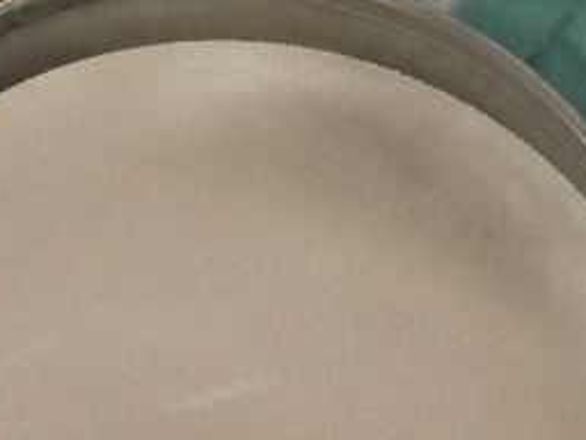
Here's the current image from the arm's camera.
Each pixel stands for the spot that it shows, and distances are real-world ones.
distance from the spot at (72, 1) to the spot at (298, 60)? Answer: About 4.4 cm apart.
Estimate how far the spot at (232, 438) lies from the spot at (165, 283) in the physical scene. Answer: About 1.6 cm, straight-line.
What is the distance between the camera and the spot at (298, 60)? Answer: I'd say 16.8 cm.
